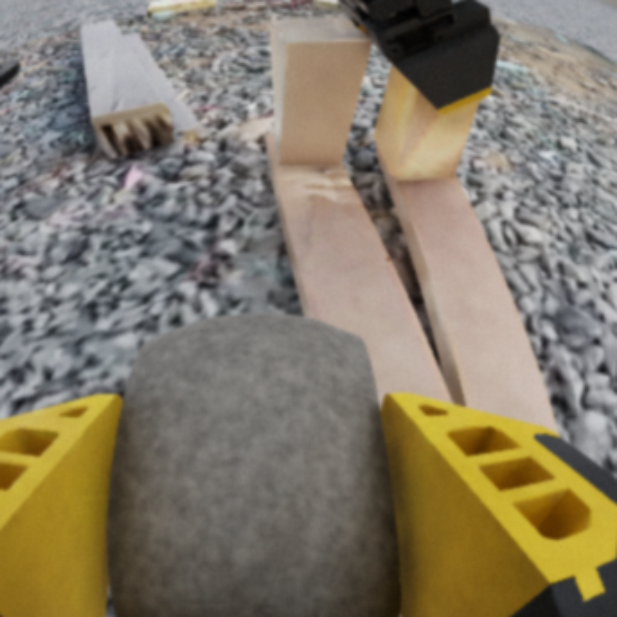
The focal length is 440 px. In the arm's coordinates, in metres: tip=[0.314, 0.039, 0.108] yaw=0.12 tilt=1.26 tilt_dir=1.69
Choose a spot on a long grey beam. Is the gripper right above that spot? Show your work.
Long grey beam: at (119, 81)
Going straight down, the gripper lands at: (255, 504)
Gap right in the picture ≈ -0.123 m
Gap up in the picture ≈ 0.353 m
Picture right, in the arm's axes = (cos(yaw), sin(yaw)) = (cos(0.12), sin(0.12)) = (0.993, 0.120)
Picture up, in the arm's axes = (-sin(yaw), cos(yaw)) = (-0.120, 0.993)
Move = gap right * picture right + gap up * picture up = -0.123 * (0.993, 0.120) + 0.353 * (-0.120, 0.993) = (-0.164, 0.336) m
Target = tip + move = (0.314, 0.039) + (-0.164, 0.336) = (0.150, 0.375) m
Length of the move = sqrt((-0.164)^2 + 0.336^2) = 0.374 m
Lined up (within 0.02 m)? 0.374 >= 0.02, so no
